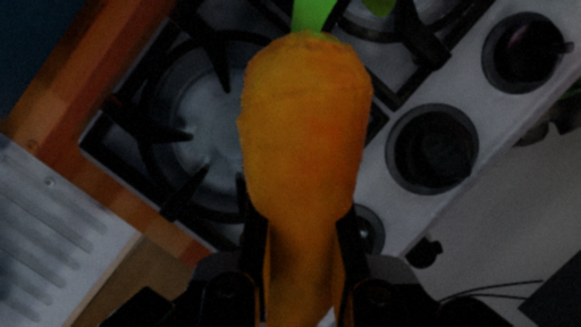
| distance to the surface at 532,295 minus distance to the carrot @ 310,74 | 793 millimetres |
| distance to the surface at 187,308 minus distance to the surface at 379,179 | -147 millimetres |
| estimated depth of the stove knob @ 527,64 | 198 millimetres |
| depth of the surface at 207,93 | 205 millimetres |
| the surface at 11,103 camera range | 173 millimetres |
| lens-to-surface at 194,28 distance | 184 millimetres |
